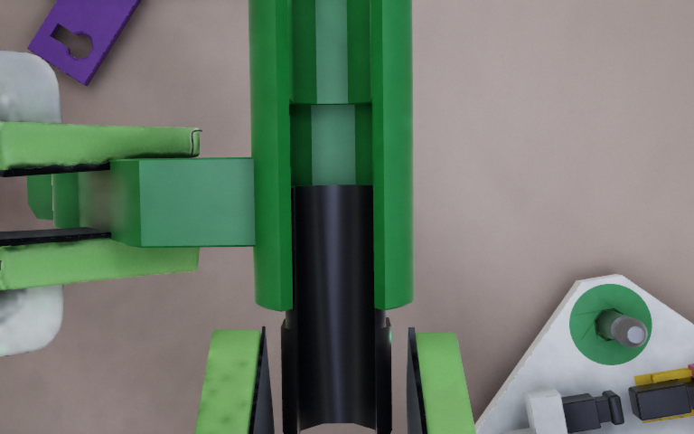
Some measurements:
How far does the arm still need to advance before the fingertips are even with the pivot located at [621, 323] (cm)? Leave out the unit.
11.7
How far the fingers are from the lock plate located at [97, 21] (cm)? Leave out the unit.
26.1
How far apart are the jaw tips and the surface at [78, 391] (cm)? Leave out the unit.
24.7
